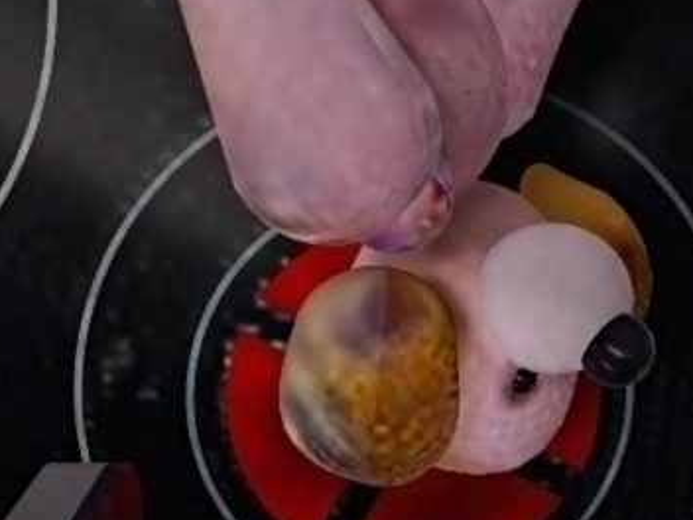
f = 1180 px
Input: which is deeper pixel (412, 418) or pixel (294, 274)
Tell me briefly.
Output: For pixel (412, 418) versus pixel (294, 274), the deeper object is pixel (294, 274).
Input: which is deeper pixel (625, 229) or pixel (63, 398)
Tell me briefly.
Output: For pixel (625, 229) versus pixel (63, 398), the deeper object is pixel (63, 398).
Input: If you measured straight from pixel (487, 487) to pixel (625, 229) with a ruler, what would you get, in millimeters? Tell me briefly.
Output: Taking depth into account, pixel (487, 487) and pixel (625, 229) are 46 mm apart.
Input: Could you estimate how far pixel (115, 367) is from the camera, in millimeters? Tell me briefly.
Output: The camera is separated from pixel (115, 367) by 162 mm.
